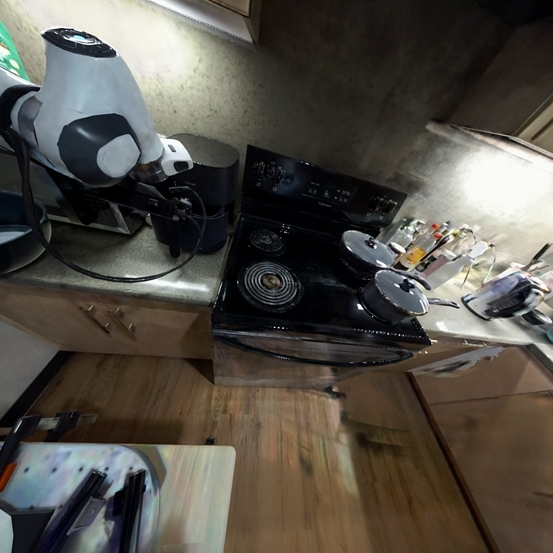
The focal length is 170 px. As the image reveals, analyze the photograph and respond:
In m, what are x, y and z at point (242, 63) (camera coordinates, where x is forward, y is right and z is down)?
(0.562, -0.116, -0.716)

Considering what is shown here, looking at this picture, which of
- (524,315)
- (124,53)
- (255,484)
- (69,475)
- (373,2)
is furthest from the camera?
(524,315)

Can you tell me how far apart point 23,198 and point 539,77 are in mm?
1167

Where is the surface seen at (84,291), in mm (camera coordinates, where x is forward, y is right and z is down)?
(491, -564, 45)

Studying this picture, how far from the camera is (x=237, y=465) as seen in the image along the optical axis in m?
0.904

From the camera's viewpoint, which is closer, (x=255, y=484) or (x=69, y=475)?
(x=69, y=475)

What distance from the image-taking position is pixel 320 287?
64.5 centimetres

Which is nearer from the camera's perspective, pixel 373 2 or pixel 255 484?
pixel 373 2

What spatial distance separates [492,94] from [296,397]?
1688 millimetres

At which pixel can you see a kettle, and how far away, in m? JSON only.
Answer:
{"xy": [514, 290], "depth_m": 0.755}

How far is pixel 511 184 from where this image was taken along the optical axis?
0.861 m

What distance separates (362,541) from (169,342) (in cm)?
140.7

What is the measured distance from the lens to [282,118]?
663 mm

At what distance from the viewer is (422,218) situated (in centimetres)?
99.8

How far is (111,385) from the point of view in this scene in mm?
985

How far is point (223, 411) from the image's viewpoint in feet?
3.393

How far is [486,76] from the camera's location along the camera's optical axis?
576 mm

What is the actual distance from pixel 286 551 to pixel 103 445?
1.109 metres
